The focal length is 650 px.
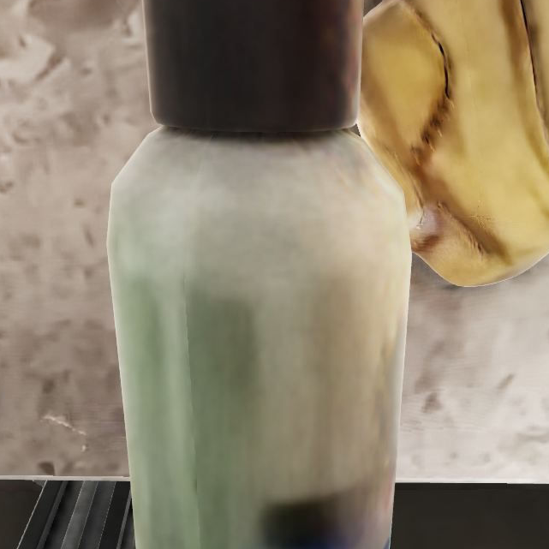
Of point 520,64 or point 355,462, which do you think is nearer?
point 355,462

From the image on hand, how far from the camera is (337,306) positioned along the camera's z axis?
0.070 meters

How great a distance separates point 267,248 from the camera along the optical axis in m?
0.067

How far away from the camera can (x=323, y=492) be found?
0.256ft

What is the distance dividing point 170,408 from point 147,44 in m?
0.043

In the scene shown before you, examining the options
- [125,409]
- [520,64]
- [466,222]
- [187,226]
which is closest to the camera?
[187,226]

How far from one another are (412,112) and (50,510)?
20.30 inches

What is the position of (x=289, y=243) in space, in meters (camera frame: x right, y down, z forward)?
(0.001, -0.003, 0.067)

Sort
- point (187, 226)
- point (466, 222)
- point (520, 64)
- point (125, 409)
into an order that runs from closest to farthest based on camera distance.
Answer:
point (187, 226) < point (125, 409) < point (520, 64) < point (466, 222)

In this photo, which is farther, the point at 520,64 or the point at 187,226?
the point at 520,64

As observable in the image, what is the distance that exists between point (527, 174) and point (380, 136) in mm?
53

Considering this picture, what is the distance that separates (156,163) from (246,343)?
0.91 inches

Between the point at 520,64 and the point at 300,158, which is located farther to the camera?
the point at 520,64

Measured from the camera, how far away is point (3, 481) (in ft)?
3.597

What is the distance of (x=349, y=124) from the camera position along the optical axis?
2.98 inches

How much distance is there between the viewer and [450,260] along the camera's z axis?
264mm

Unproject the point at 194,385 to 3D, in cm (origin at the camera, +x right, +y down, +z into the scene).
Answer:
(-0.9, 1.3, 7.4)

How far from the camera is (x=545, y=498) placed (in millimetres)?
1105

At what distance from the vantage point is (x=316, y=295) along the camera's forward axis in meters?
0.069

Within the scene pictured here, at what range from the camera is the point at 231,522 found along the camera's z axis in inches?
3.11

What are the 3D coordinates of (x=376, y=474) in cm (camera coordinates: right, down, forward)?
(1.3, 2.5, 8.3)

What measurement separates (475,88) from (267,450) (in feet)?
0.577

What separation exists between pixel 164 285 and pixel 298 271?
0.050 ft
